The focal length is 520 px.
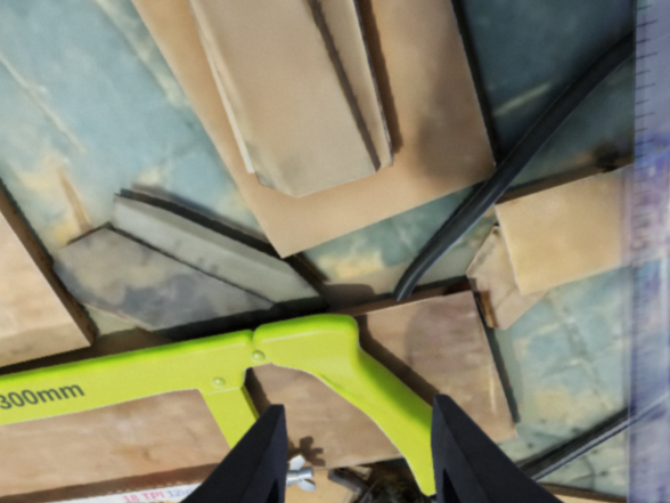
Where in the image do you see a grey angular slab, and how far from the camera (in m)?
(99, 266), 0.227 m

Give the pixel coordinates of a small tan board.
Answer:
(562,225)

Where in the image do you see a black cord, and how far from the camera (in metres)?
[523,149], 0.182 metres

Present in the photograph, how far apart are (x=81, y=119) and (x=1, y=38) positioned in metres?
0.035

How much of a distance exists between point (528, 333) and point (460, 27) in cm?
14.2

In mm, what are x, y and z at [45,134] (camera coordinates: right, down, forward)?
(-111, -45, 202)

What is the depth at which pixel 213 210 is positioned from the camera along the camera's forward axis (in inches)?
8.51

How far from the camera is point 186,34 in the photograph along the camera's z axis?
0.173m

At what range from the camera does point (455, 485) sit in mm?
88

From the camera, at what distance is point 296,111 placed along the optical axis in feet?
0.543

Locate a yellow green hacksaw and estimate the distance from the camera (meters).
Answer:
(76, 391), 0.243 meters

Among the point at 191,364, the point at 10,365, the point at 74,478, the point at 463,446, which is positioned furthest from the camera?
the point at 74,478

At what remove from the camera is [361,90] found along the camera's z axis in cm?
16.7

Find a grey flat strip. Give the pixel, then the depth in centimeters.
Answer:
(283, 289), 23.0 centimeters

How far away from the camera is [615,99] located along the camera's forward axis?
0.186 m

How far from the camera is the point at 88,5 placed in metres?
0.177

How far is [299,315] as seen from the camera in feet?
0.781

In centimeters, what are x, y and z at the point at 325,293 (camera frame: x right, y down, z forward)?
(-0.4, 1.9, 23.7)

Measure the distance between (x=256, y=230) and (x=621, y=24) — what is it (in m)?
0.152

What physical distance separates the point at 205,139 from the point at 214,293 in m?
0.069

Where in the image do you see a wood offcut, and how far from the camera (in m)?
(282,43), 0.155 m

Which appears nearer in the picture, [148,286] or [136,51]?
[136,51]
